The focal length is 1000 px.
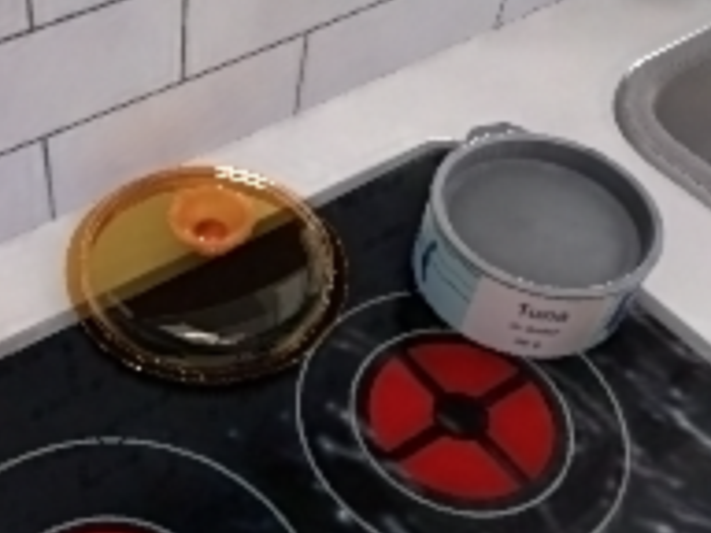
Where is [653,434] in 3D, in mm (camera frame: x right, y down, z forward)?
(80, 47, 289)

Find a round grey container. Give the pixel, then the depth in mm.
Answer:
(561, 279), 294 mm

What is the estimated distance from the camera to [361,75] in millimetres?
375

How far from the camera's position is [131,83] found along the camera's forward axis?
297mm

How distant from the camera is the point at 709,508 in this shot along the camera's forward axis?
27.6 cm

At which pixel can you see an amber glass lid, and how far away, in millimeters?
[275, 264], 287 millimeters

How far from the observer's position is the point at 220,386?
27.5 centimetres

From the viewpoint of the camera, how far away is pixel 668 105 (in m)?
0.42

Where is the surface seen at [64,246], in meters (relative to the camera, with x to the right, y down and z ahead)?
(-0.092, -0.007, 0.306)

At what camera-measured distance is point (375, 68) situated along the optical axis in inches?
14.87

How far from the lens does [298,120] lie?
36.1cm

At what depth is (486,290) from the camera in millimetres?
285
